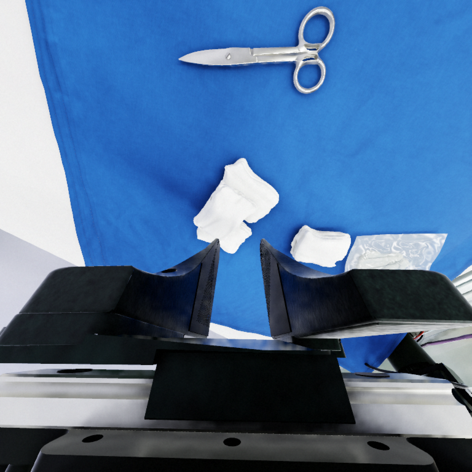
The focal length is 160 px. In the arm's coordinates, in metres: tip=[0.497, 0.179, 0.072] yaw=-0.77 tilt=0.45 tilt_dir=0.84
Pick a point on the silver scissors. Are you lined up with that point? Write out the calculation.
Silver scissors: pixel (238, 58)
Where the gripper would land: (239, 217)
Gap right in the picture ≈ 0.001 m
Gap up in the picture ≈ 0.143 m
Picture right, in the arm's axes = (cos(yaw), sin(yaw)) = (cos(-0.77), sin(-0.77)) = (0.718, -0.696)
Picture up, in the arm's axes = (-sin(yaw), cos(yaw)) = (0.696, 0.718)
Move = gap right * picture right + gap up * picture up = 0.001 * (0.718, -0.696) + 0.143 * (0.696, 0.718) = (0.100, 0.102) m
Goal = tip + move = (0.497, 0.179) + (0.100, 0.102) = (0.597, 0.281) m
Distance to move = sqrt(0.100^2 + 0.102^2) = 0.143 m
Lined up (within 0.02 m)? 0.143 >= 0.02, so no
